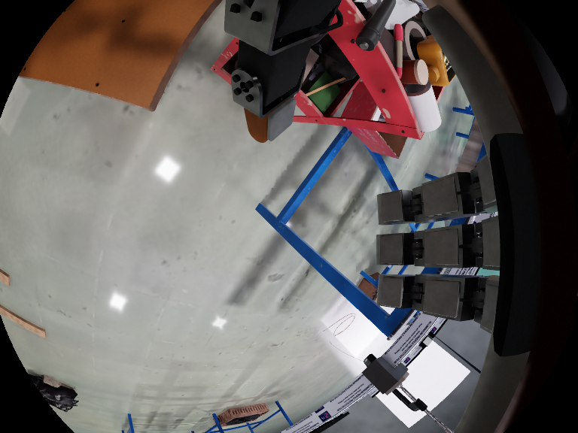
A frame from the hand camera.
What distance is pixel (426,116) from the camera at (meters)? Return JSON.
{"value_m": 0.278}
How far off is the small canister @ (415,76) from whoever took this picture (meters)? Return JSON.
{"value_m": 0.227}
Along the viewing direction, how far away is pixel (229,318) (meters)? Return JSON.
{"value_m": 1.240}
Pixel (141,329) farther than pixel (465,210) by (meters)? Return JSON.
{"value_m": 0.812}
Can you see whether the grey mallet @ (373,28) or pixel (326,228) is farther from the camera? Return JSON.
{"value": "pixel (326,228)"}
Which would the camera see as farther away: pixel (338,141) or pixel (322,178)? Return JSON.
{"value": "pixel (322,178)"}
How far from the grey mallet @ (373,28) is the small canister @ (415,76) (meters)? Return JSON.
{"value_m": 0.113}
